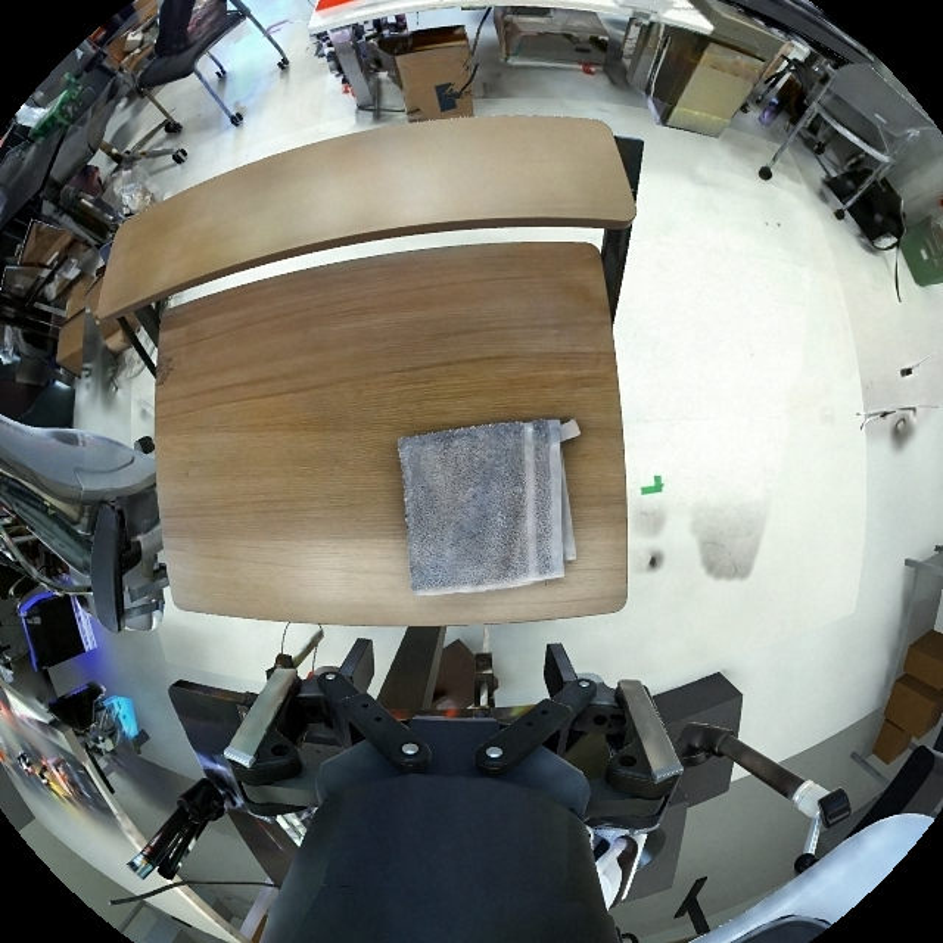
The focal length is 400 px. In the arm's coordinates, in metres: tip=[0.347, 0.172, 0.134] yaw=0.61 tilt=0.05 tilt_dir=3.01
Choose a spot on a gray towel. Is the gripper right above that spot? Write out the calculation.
Gray towel: pixel (510, 485)
Spot straight below the gripper: (473, 556)
Error right in the image: about 0.038 m
Error up in the image: about 0.074 m
Image right, in the arm's axes = (cos(yaw), sin(yaw)) = (cos(0.61), sin(0.61)) = (0.820, 0.573)
Image up, in the arm's axes = (-sin(yaw), cos(yaw)) = (-0.573, 0.820)
Move = error right * image right + error up * image up = 0.038 * (0.820, 0.573) + 0.074 * (-0.573, 0.820) = (-0.011, 0.082) m
Target = tip + move = (0.347, 0.172) + (-0.011, 0.082) = (0.336, 0.254) m
Distance to move = sqrt((-0.011)^2 + 0.082^2) = 0.083 m
Lined up (within 0.02 m)? 0.083 >= 0.02, so no
